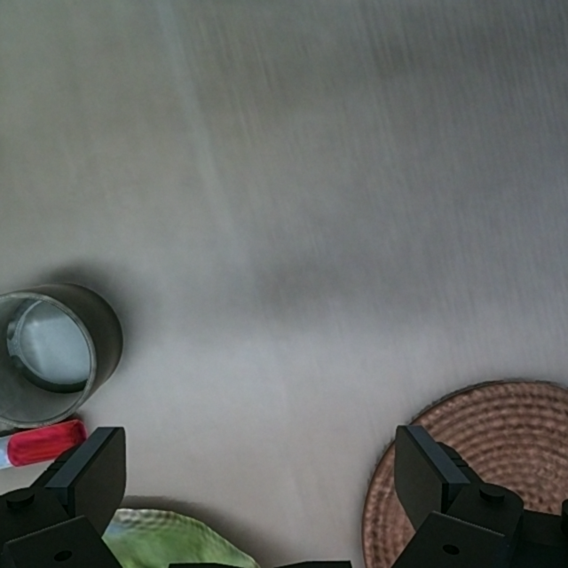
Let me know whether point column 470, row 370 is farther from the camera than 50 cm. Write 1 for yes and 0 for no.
0

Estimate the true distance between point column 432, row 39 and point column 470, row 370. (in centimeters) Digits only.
16.5

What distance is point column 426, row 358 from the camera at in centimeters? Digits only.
24.4

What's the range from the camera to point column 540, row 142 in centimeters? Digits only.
23.2

